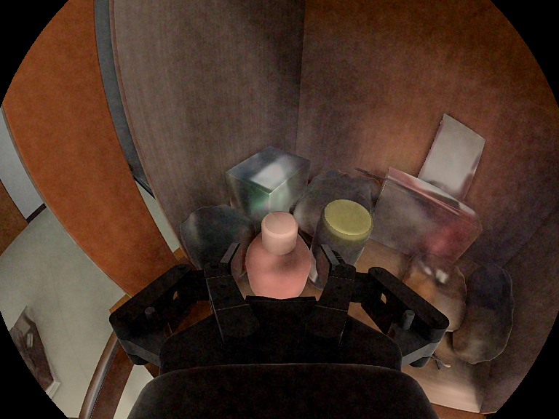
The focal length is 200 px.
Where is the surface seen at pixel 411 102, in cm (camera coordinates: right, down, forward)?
(18.9, -15.3, 22.2)

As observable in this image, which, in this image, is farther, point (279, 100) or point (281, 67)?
point (279, 100)

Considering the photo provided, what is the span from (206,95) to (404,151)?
28.9 centimetres

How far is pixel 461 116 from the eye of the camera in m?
0.183

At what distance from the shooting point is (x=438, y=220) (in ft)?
0.741

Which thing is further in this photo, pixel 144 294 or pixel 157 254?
pixel 157 254

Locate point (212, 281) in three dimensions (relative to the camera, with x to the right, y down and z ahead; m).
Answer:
(-0.029, 0.032, 0.083)

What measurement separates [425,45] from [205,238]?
36.8 cm

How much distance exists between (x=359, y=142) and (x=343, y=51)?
154 mm

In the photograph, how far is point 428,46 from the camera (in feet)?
0.514

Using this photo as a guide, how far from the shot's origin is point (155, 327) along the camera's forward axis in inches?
2.47

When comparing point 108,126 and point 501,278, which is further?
point 501,278

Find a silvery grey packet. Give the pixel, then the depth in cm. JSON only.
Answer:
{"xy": [440, 163], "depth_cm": 23.1}

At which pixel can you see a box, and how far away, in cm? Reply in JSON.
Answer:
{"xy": [413, 206], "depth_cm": 24.0}

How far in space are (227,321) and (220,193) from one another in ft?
0.774

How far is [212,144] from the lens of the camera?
0.225 metres

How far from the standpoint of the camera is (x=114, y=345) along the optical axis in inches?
5.32

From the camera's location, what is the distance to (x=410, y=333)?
0.199 ft

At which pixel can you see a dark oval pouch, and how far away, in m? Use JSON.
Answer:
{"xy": [488, 292], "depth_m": 0.163}

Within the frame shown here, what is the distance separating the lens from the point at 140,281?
0.179 meters
